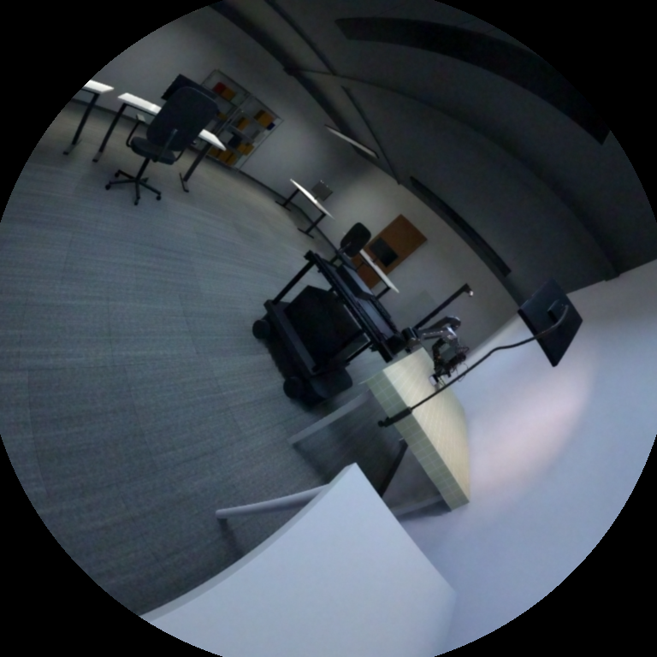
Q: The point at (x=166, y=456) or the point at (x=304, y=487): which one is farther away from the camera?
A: the point at (x=304, y=487)
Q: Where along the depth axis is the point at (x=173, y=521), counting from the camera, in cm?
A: Close to 54.8 centimeters.
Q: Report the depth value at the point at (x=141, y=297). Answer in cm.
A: Depth: 108.4 centimeters.
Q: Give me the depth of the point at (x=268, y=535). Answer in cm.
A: Depth: 77.2 centimeters.
